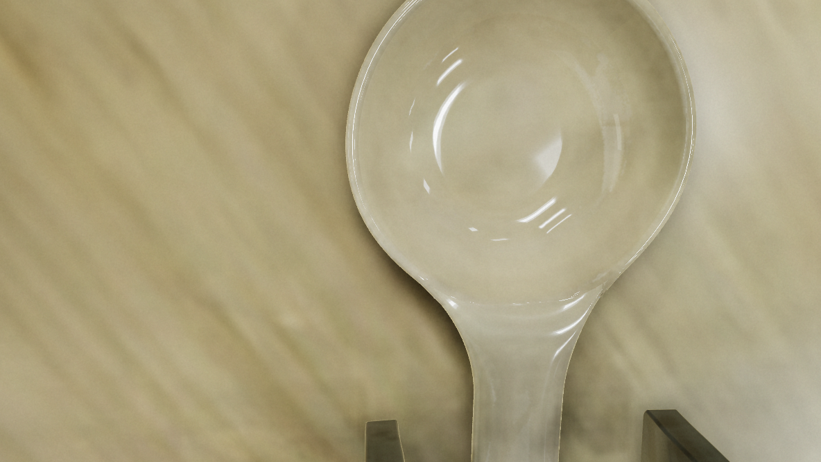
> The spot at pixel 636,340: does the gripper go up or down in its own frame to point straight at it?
up
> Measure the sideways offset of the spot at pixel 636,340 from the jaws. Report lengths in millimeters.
right 28
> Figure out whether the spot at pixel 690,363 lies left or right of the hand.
right
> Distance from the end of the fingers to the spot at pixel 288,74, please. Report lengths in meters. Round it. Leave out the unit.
0.10
